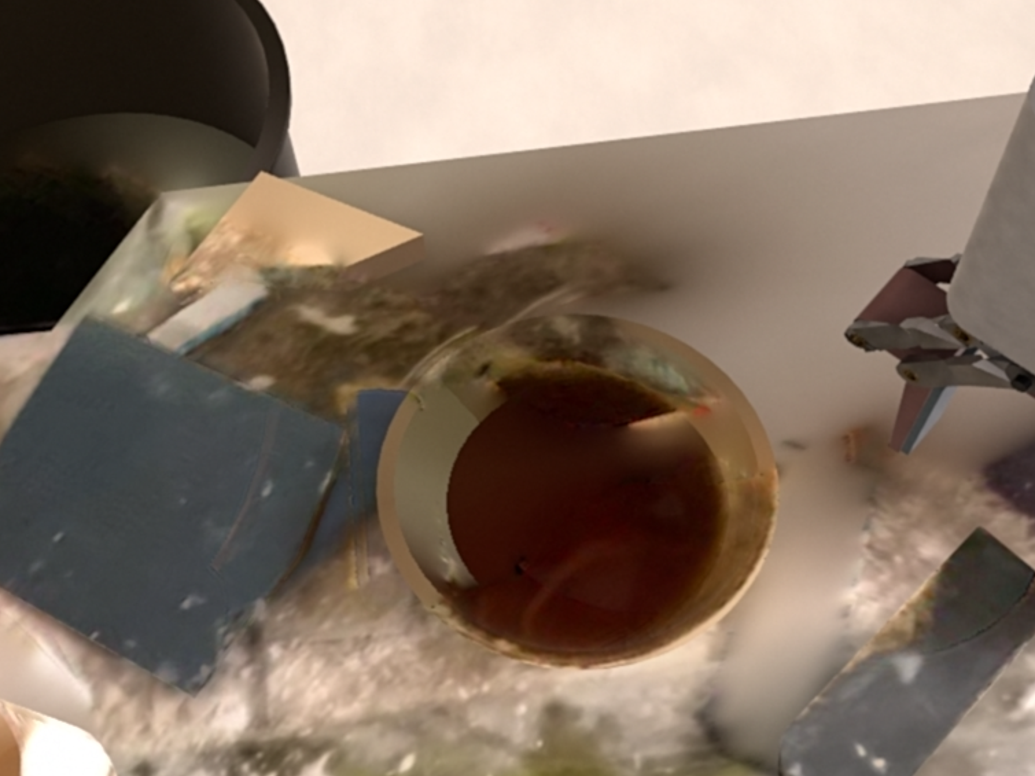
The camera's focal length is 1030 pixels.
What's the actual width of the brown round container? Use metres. 0.174 m
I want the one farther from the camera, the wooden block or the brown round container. The wooden block
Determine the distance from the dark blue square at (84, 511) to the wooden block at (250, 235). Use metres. 0.173 m
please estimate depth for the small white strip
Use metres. 0.546 m
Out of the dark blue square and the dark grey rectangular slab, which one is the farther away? The dark blue square
